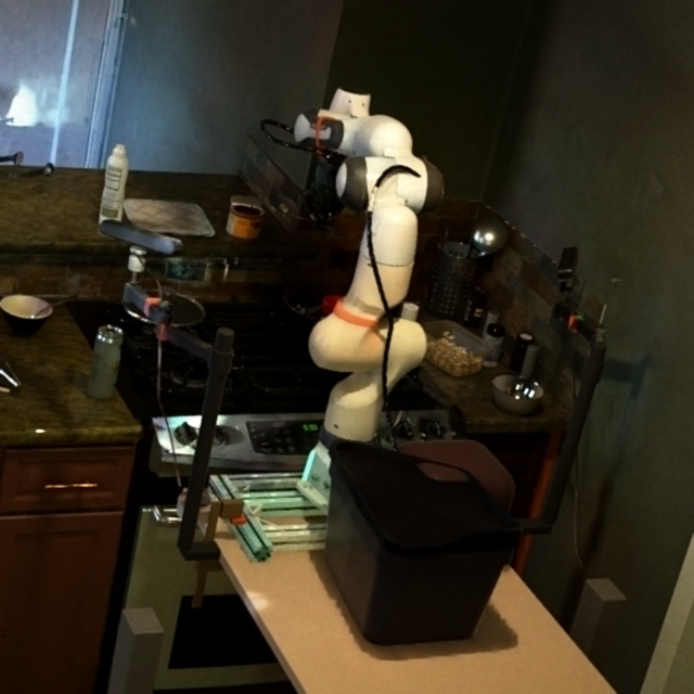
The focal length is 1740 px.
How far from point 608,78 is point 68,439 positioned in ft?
4.908

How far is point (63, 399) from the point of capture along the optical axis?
3.690m

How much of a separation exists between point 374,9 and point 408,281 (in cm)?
95.4

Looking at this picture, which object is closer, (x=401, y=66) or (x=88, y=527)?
(x=88, y=527)

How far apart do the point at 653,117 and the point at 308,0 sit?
95.1 cm

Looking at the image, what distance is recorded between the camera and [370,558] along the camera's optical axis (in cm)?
323.3

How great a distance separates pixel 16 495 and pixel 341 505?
721mm

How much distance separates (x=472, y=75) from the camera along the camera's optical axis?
171.17 inches

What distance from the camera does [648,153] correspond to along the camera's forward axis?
3888mm

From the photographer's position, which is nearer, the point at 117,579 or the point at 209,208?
the point at 117,579

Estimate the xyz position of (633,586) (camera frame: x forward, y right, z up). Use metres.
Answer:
(3.943, 0.650, -0.541)

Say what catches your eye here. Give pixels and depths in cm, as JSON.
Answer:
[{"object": "black bin lid", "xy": [419, 528], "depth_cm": 323.7}, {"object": "black plastic bin", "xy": [414, 593], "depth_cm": 322.4}, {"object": "dark spice jar", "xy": [471, 313], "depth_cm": 448.4}, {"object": "black stove", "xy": [130, 344], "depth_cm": 392.1}]

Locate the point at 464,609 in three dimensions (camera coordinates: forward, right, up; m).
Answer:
(3.300, 0.223, -0.498)

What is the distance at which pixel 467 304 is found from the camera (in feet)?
14.733

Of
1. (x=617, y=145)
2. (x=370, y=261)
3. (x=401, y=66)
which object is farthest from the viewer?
(x=401, y=66)

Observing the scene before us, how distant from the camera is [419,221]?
447.6 cm

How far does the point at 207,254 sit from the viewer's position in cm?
421.3

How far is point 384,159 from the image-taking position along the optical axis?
348.6 centimetres
